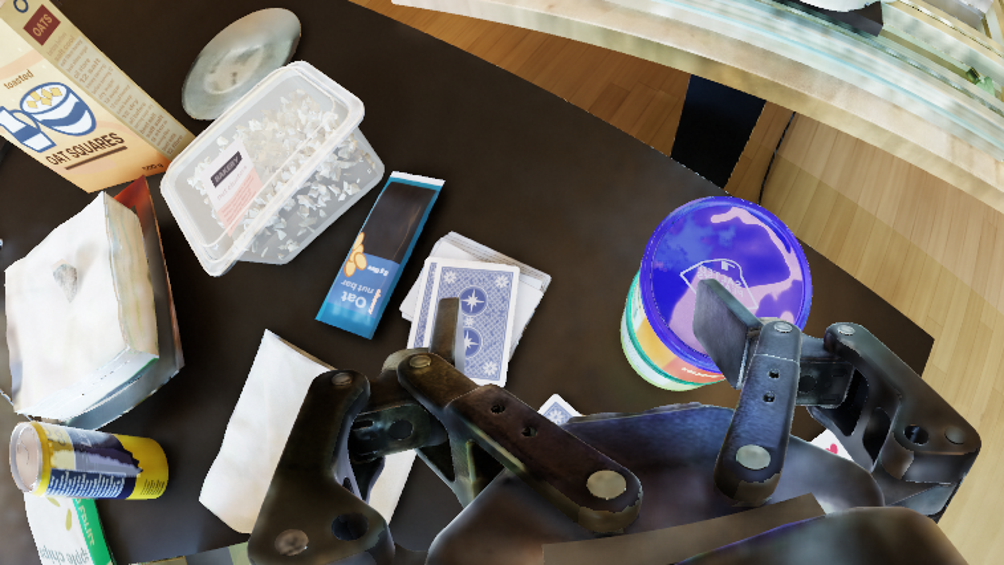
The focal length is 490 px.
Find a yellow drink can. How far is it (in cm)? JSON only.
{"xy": [92, 467], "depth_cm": 25.0}
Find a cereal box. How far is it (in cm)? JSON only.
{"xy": [105, 117], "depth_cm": 36.5}
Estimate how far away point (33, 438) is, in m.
0.21
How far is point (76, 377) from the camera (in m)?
0.30
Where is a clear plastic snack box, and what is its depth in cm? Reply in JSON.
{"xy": [252, 153], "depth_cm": 35.5}
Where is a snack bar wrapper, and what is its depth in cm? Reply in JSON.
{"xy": [393, 216], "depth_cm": 37.8}
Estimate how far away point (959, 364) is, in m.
0.84
